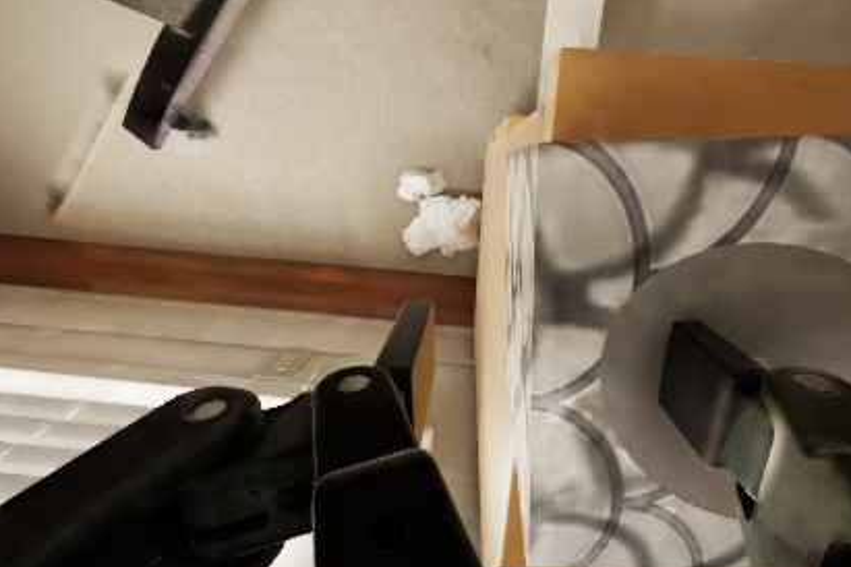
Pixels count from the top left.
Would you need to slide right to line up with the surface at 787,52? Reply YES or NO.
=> YES
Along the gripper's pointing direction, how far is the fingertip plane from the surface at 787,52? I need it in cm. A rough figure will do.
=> The surface at 787,52 is 32 cm ahead.
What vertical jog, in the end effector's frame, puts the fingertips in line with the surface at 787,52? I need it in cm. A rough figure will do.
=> It's 14 cm up.
